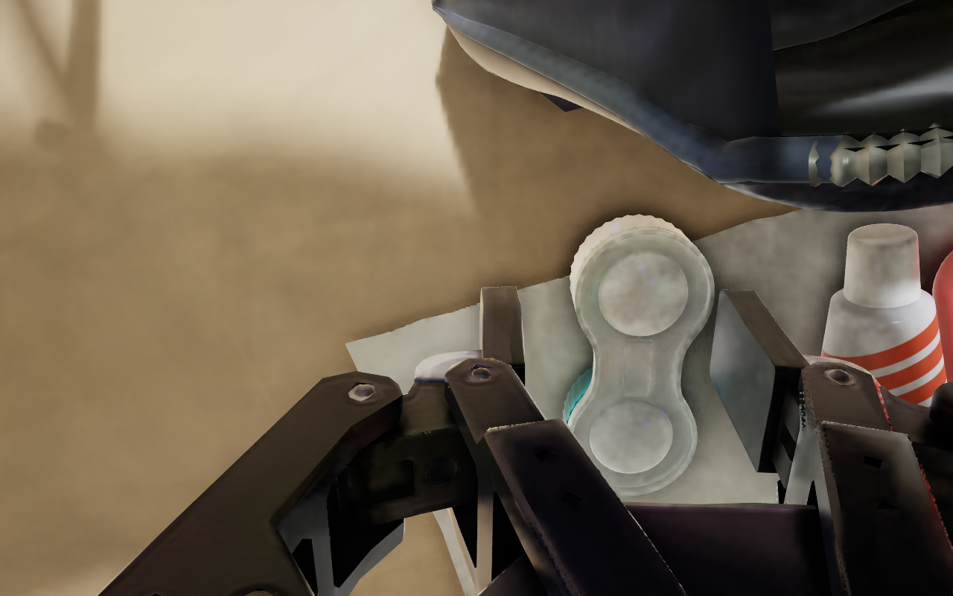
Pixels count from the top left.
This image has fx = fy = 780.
Test item: indicate whether the spot at pixel <219, 372> is located left or right of the gripper. left
Work out how far the spot at pixel <219, 372> is from the camera's viewpoint. In meters, please. Digits only. 0.196
Say the move that gets the fingers lined up with the spot at pixel <282, 142>. In meters, please. Digits only. Use signs: + is right and down. -0.074, -0.037
Compute the displacement from the fingertips to the spot at pixel <336, 59> in the end-effector frame. In meters, please. Digits only. Use signs: + is right and down and forward. -0.060, -0.055, 0.016
